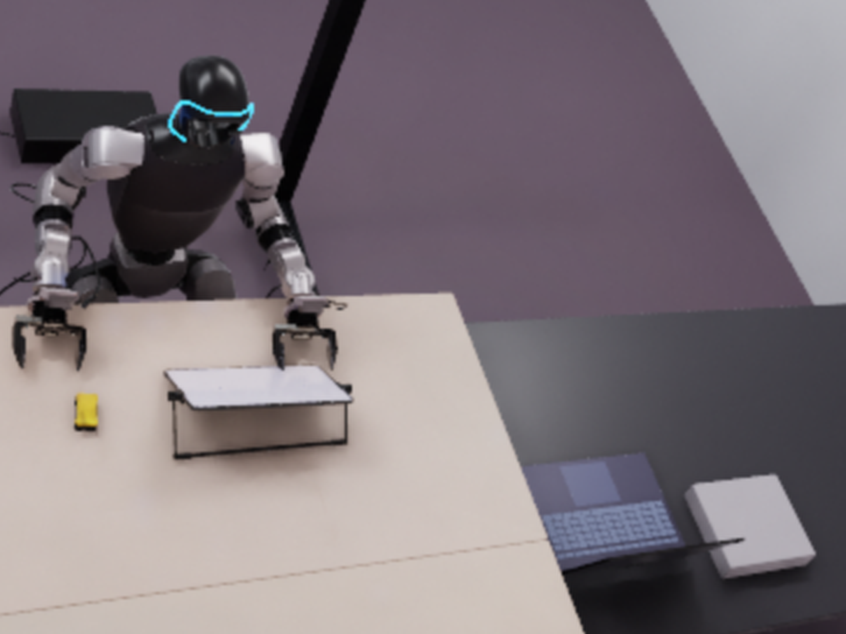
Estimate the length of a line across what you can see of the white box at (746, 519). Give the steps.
Actual span ≈ 20.5 cm
Edge pixels: (729, 480), (770, 570)
Apparent span = sqrt((770 - 729)^2 + (570 - 480)^2) = 99 px
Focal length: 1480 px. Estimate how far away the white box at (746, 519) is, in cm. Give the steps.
Depth = focal length * actual span / apparent span = 1480 * 20.5 / 99 = 306.5 cm
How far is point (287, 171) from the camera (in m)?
3.814
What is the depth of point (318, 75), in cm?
357.7
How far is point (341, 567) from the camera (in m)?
2.513
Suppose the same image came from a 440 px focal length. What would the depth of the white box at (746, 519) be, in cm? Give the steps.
Depth = focal length * actual span / apparent span = 440 * 20.5 / 99 = 91.1 cm
